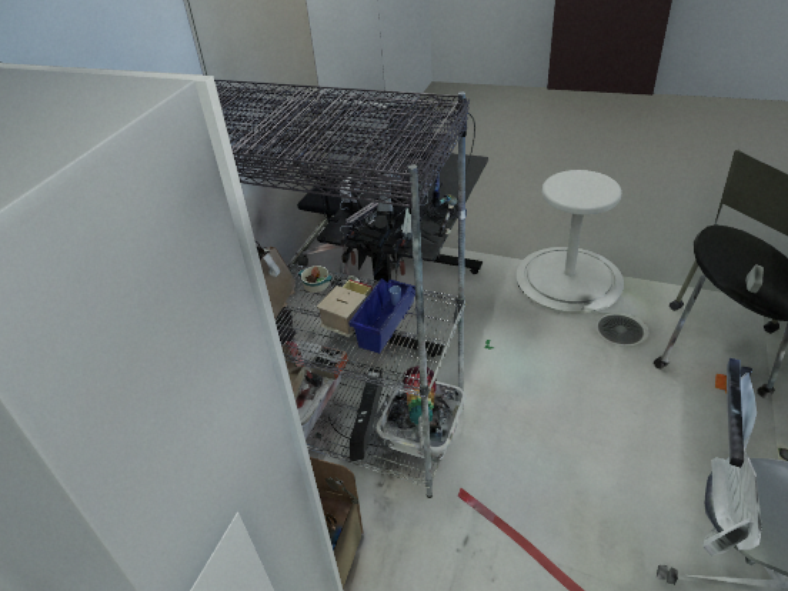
[request] Does the blue long plastic bin at (x=384, y=314) measure less than 0.12 m from side to side?
A) Yes B) No
[reply] B
[request] How far off is the long black bar at (x=360, y=434) from the blue long plastic bin at (x=384, y=314)?
A) 2.11 m B) 0.28 m C) 1.07 m D) 0.55 m
[reply] D
[request] Does the blue long plastic bin at (x=384, y=314) or the round footed stool sit farther from the camera?
A) the blue long plastic bin B) the round footed stool
[reply] B
